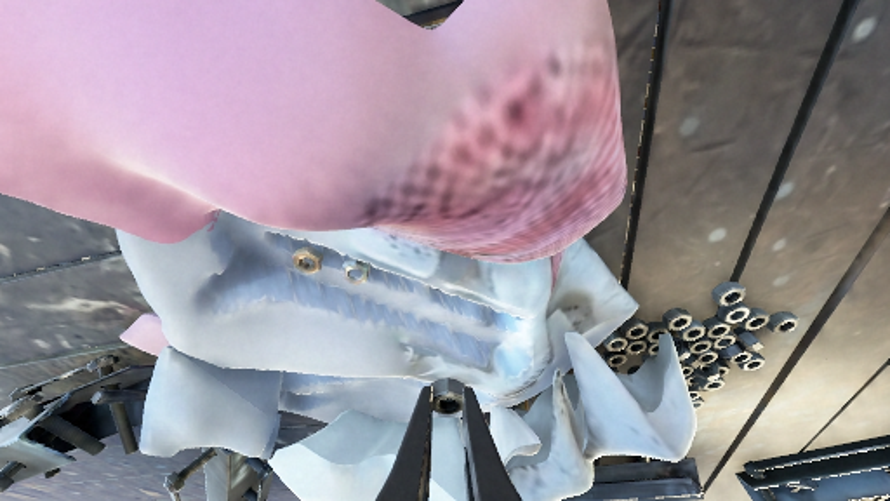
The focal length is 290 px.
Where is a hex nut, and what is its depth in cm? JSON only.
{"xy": [449, 402], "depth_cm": 10.4}
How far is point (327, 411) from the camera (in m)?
0.227
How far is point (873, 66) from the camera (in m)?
0.109
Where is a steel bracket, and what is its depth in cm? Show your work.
Location: (21, 458)
Endpoints: (26, 396), (54, 469)
Span in pixels = √((54 - 26)² + (469 - 396)²) = 78 px
True span ≈ 5.1 cm
Distance from the camera = focal length · true span / span in pixels = 290 · 5.1 / 78 = 19.0 cm
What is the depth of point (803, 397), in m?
0.225
